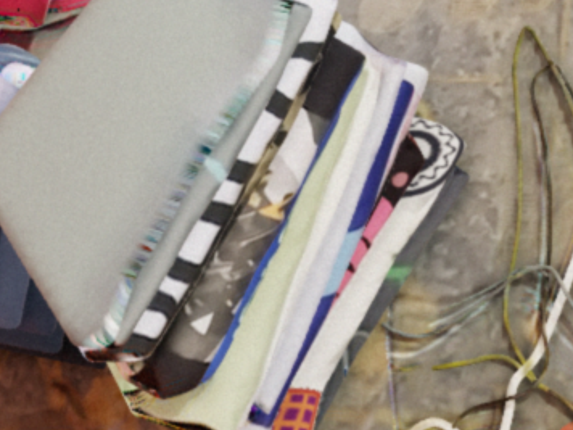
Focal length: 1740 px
Measured from the camera, the farther of the surface at 417,105 and the surface at 134,253 is the surface at 417,105.
Measured in 3D, the distance from the folded grey shirt at 161,116 to the surface at 129,82 is 0.03 m.
The distance from the camera to the folded grey shirt at 161,116 is 1.07 m.
